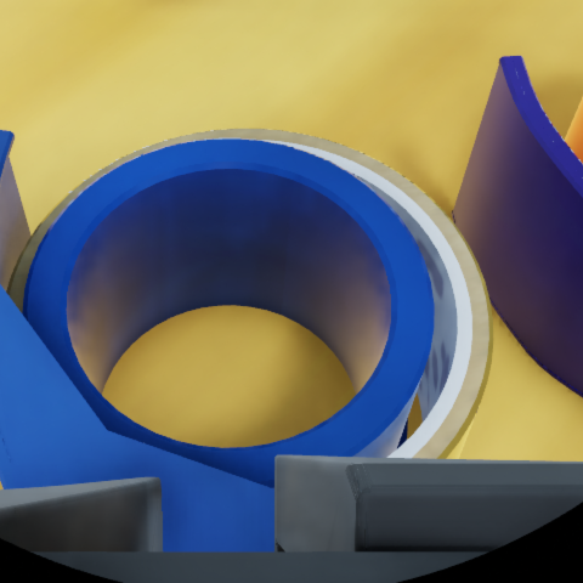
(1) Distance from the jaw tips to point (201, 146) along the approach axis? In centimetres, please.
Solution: 8.0
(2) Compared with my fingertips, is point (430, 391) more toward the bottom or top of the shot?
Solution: Top
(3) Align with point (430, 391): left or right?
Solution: right
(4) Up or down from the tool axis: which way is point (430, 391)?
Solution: down
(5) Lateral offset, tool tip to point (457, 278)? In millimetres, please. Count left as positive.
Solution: -42
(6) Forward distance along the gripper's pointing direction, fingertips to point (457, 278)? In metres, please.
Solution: 0.067
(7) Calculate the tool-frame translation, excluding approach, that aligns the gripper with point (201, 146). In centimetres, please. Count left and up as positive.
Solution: 0.6, 4.1
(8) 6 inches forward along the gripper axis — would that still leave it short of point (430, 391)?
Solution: No
